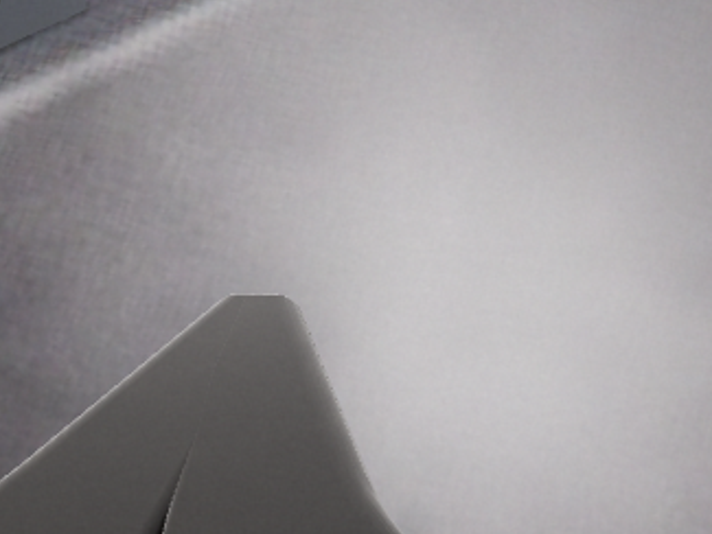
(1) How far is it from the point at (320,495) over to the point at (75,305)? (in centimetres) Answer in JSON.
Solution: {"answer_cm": 6.9}
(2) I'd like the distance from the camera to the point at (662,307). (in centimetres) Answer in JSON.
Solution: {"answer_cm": 11.0}
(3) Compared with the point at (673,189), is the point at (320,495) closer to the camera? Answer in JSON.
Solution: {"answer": true}
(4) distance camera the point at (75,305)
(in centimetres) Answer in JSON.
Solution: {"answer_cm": 11.0}
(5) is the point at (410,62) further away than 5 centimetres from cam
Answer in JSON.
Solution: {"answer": true}
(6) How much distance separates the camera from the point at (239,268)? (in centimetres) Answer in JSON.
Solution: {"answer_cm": 11.1}
